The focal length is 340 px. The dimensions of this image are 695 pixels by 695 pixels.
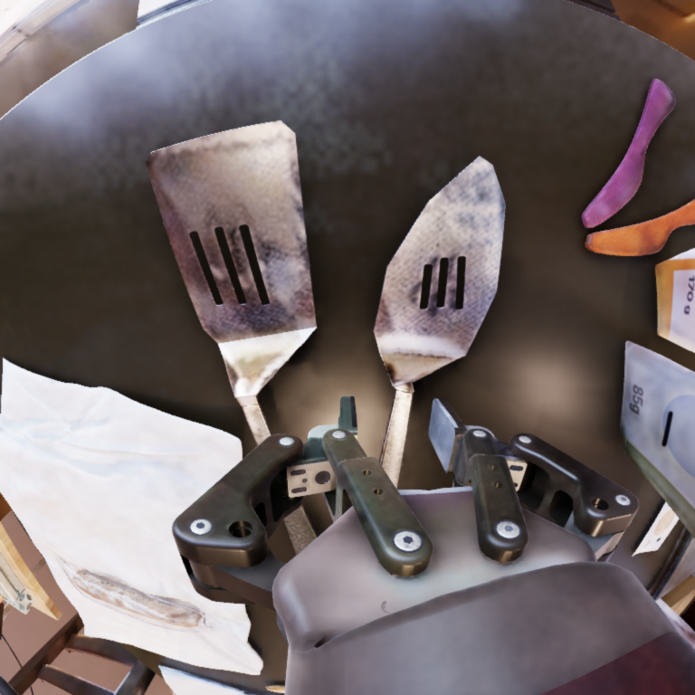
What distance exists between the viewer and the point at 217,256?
13.1 cm

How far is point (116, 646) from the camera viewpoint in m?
0.388

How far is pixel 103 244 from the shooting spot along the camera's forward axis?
152mm

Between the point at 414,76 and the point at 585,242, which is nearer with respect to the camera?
the point at 414,76

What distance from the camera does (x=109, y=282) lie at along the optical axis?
6.20 inches

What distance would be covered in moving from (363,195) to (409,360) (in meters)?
0.084

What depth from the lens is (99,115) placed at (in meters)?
0.130

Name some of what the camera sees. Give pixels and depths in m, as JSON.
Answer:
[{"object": "packaged snack stick", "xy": [157, 611], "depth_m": 0.193}, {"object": "small white packet", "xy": [660, 531], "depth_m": 0.229}, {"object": "slotted spatula", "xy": [403, 341], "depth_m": 0.165}, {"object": "purple knife", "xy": [610, 197], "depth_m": 0.145}, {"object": "orange knife", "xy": [656, 229], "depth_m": 0.149}]

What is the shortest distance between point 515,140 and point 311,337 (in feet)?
0.503

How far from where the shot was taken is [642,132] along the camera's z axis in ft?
0.432

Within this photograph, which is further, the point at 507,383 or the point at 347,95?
the point at 507,383

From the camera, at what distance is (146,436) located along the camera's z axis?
17.3cm

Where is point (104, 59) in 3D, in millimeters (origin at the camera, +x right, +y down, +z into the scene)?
(-155, -184, 119)

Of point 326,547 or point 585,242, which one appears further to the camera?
point 585,242

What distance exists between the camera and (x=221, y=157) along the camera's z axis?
103 mm

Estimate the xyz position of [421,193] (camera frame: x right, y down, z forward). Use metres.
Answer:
(0.036, -0.075, 0.151)

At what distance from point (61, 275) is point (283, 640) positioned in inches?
14.41

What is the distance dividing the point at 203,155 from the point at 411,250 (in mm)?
91
